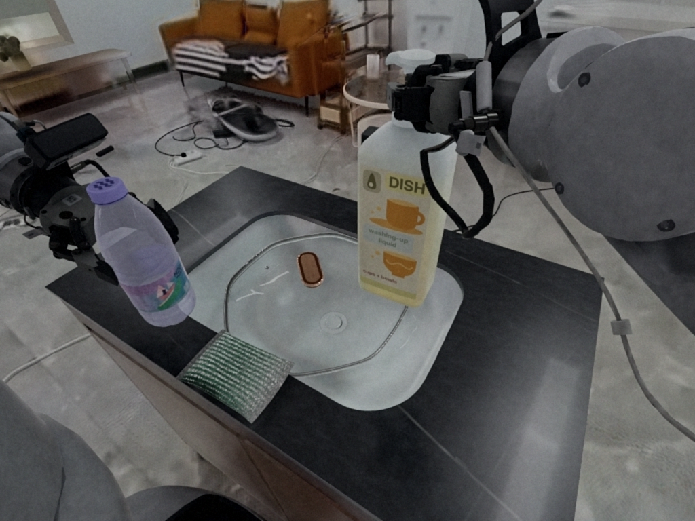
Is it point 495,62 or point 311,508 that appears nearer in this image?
point 495,62

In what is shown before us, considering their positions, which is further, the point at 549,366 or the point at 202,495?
the point at 202,495

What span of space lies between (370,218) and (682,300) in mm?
315

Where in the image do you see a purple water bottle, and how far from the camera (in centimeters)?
[134,233], 38.1 centimeters

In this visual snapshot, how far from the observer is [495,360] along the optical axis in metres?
0.489

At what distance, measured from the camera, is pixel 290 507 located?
26.36 inches

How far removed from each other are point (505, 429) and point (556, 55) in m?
0.393

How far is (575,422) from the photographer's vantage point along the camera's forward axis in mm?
426

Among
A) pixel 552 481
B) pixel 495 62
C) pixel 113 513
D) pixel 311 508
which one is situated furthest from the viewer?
pixel 311 508

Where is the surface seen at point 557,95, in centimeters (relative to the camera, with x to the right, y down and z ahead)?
(9.5, -7.5, 16.4)

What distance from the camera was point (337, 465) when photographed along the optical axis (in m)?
0.400

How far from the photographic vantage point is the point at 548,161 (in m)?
0.173

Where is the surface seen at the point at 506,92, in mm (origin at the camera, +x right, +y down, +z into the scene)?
(89, -94, 202)

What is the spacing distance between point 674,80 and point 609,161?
0.032m

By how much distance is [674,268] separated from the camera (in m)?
0.149

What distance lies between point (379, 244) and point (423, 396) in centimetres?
19.8

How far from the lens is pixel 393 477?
1.277ft

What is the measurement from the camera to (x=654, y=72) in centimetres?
12.3
